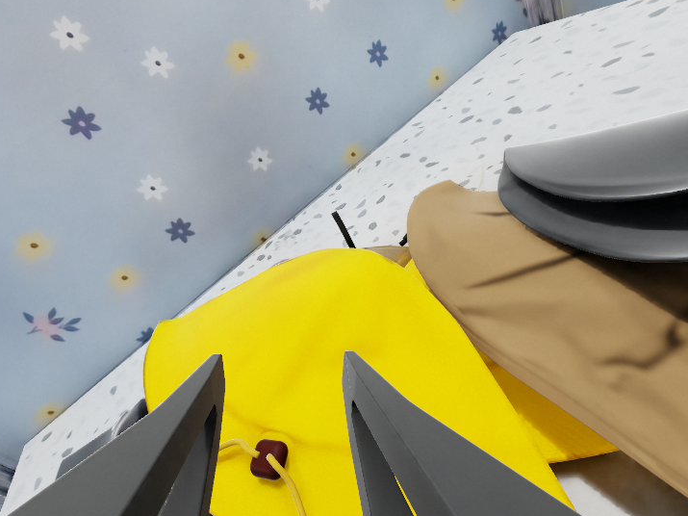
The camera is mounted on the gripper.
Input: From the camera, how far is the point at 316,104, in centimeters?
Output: From the lens, the point at 316,104 is about 54.1 cm away.
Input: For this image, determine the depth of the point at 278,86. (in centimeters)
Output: As far as I can tell, the point at 278,86 is 50.4 cm from the camera.
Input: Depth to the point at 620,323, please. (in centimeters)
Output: The distance between the lens and the point at 620,323 is 17.9 cm.
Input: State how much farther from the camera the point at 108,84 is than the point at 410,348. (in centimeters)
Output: Seen from the camera, the point at 108,84 lies further off than the point at 410,348 by about 20.9 cm.
